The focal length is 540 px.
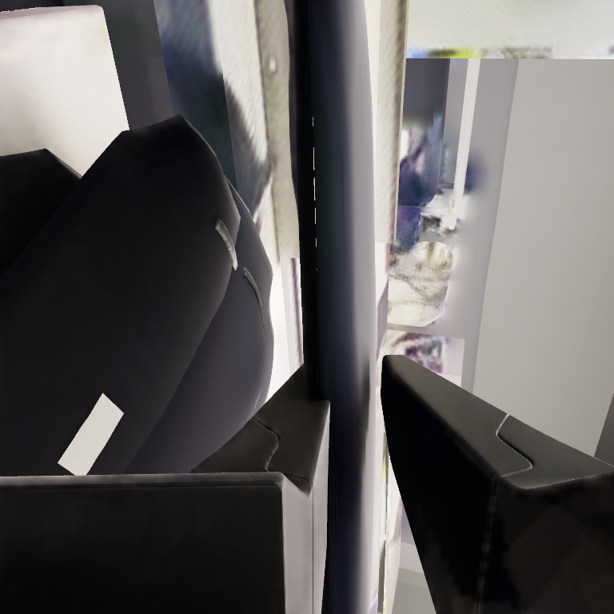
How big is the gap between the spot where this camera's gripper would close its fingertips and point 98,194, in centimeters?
15.5

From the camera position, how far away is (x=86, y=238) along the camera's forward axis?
0.213 meters

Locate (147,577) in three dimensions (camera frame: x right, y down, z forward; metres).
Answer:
(-0.011, 0.019, 0.039)

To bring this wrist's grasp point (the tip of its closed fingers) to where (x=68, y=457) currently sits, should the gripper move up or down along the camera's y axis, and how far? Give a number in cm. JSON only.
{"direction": "down", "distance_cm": 4.4}

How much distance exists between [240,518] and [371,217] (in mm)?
87

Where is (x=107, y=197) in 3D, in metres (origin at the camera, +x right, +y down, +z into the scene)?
(-0.082, -0.045, 0.222)

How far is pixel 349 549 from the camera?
9.3 cm

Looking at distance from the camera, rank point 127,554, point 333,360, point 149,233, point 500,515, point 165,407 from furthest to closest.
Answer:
point 165,407 → point 149,233 → point 333,360 → point 500,515 → point 127,554

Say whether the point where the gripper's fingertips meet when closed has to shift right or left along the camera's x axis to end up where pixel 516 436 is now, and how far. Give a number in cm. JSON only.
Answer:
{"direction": "right", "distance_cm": 1.8}

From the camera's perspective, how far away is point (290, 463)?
63 millimetres

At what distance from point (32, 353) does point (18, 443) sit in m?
0.032

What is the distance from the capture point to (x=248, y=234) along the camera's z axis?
353 millimetres

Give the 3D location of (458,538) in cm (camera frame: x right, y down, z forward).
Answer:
(2.0, 3.0, 7.1)

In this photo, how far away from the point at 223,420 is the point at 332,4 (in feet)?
0.906

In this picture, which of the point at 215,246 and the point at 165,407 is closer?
the point at 165,407

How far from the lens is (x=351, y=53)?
0.085 metres

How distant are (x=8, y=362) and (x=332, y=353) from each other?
0.150m

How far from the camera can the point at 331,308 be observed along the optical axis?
0.082 m

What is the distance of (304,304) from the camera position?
0.084 m

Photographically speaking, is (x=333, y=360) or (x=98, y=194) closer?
(x=333, y=360)

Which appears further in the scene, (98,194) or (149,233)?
(149,233)

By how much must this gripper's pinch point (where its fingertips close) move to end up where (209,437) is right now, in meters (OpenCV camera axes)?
(-0.065, 0.060, 0.199)

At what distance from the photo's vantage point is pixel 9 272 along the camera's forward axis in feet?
0.626

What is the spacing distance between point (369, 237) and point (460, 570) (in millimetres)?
64

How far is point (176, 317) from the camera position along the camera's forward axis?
0.267 meters

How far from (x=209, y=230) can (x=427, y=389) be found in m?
0.221

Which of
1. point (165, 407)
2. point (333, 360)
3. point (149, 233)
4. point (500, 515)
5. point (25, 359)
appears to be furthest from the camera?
point (165, 407)
